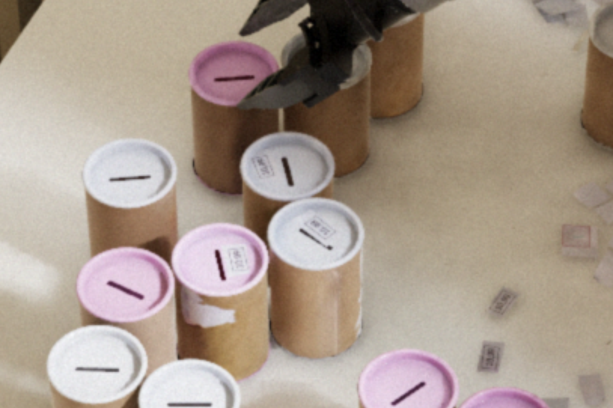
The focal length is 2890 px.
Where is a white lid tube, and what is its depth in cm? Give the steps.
Location: (297, 295)
Endpoints: (271, 304), (361, 304)
Span in the image = 361 - 271 = 90 px
Actual span ≈ 6.8 cm
Distance = focal length · actual span / span in the image = 2890 · 6.8 / 90 = 218.4 cm
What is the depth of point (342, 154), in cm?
233.1
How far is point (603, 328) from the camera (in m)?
2.23
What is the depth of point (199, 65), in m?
2.30
